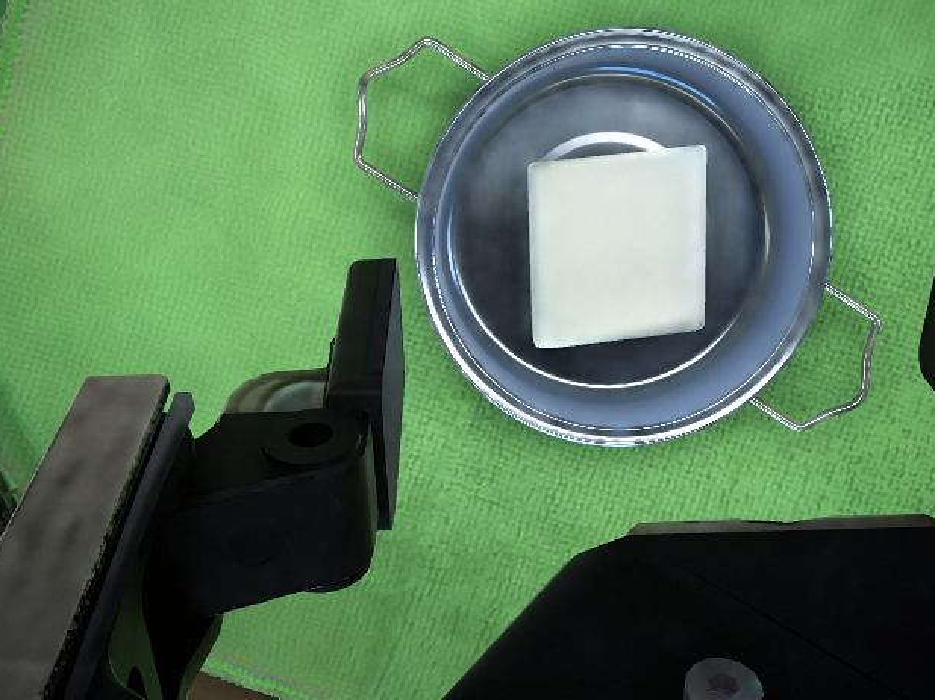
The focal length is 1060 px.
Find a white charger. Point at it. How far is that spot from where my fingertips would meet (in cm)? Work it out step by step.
Where the fingertips would meet: at (652, 285), depth ≈ 17.2 cm
White charger: at (637, 220), depth ≈ 25.6 cm
Ahead = object depth − fingertip depth = 25.6 − 17.2 = 8.4 cm
Right of the fingertips ≈ 0.9 cm
Down from the fingertips ≈ -2.0 cm
Total distance = √(ahead² + right² + down²) = √(8.4² + 0.9² + (-2.0)²) = 8.7 cm
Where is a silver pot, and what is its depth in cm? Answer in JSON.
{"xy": [702, 370], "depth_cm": 28.2}
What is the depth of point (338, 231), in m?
0.282
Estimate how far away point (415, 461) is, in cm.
29.1
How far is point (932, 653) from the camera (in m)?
0.085
